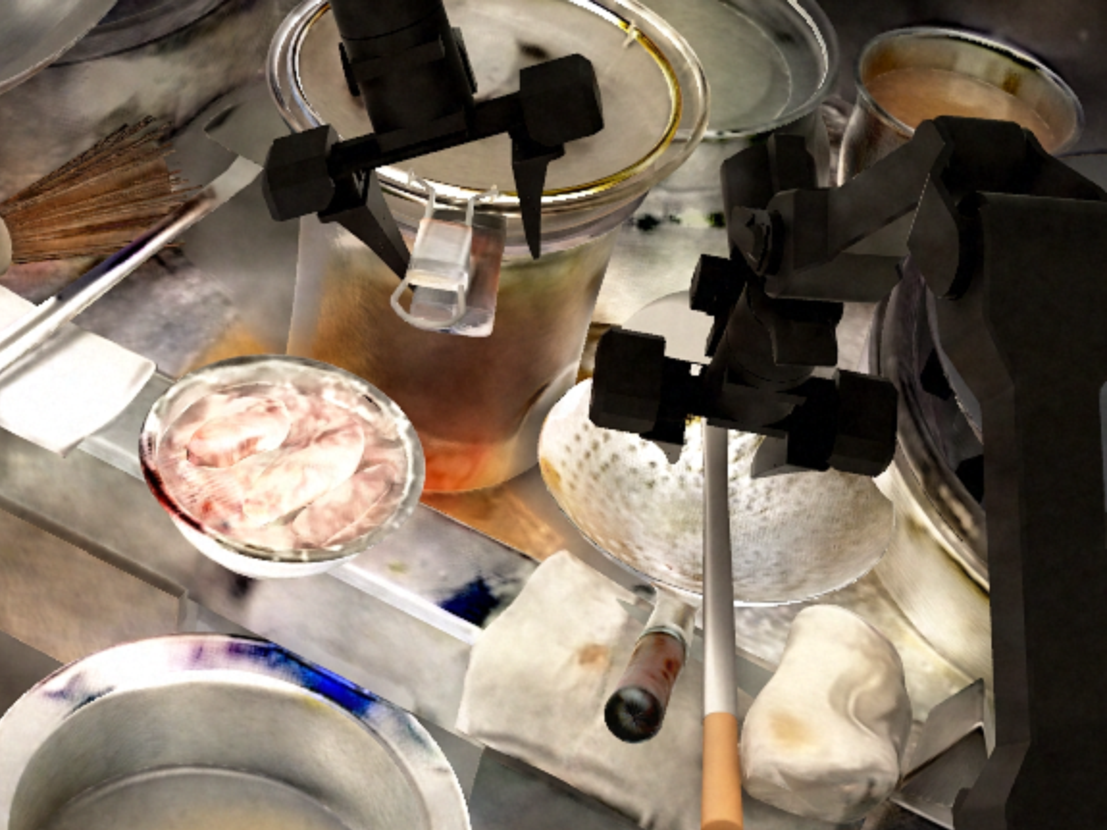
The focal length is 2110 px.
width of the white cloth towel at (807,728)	0.09 metres
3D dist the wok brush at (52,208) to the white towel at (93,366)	0.15 metres
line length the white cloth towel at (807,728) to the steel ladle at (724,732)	0.05 metres
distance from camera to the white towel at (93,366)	1.33 metres
